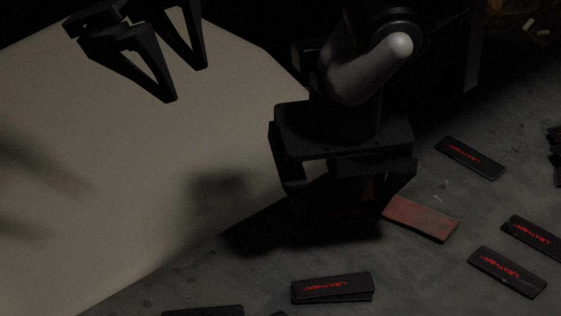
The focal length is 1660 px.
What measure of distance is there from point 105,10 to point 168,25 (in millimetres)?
108

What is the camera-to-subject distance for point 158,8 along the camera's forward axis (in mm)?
1321

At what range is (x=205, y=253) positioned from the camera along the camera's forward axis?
137.4 cm

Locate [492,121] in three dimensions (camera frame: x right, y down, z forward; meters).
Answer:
(0.191, -0.033, 1.501)

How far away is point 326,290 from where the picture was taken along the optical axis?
1335 mm

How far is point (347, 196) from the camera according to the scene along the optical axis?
142.5 centimetres

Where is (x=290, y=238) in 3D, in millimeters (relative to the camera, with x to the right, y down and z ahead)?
(8, 67, 1387)

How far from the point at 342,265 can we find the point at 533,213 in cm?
17.6

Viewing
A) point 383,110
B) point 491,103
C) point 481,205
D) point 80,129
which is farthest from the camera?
point 80,129

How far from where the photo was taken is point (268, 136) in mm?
1344

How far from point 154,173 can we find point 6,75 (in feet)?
0.711

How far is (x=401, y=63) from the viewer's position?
1231mm

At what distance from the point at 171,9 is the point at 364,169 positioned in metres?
0.545

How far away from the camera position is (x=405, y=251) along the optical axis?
4.518 feet

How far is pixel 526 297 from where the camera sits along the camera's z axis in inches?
52.78

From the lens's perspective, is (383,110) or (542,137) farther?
(542,137)

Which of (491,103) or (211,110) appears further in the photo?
(211,110)
